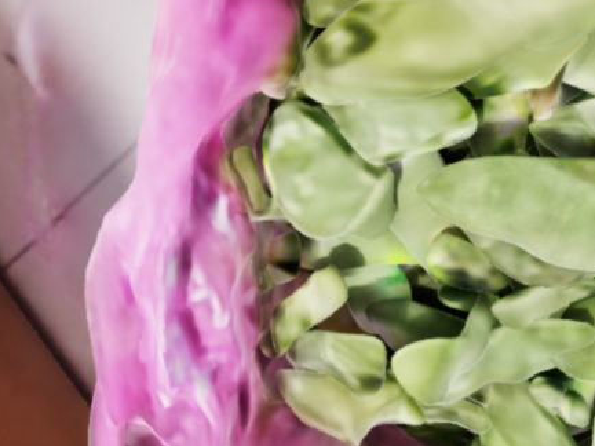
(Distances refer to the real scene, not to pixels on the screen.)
The distance separating the spot at (170,68) and the spot at (103,183) is roughly 0.201 m.
The spot at (351,86) has a depth from the camera of 0.127 m.
Checking the spot at (517,222) against the spot at (103,183), the farther from the camera turns out to be the spot at (103,183).
The spot at (223,262) has a depth from the camera of 0.140 m.
From where the picture was taken, the spot at (170,68) is about 0.125 m away.
Of the spot at (300,15) and the spot at (120,134), the one nearer the lens is the spot at (300,15).
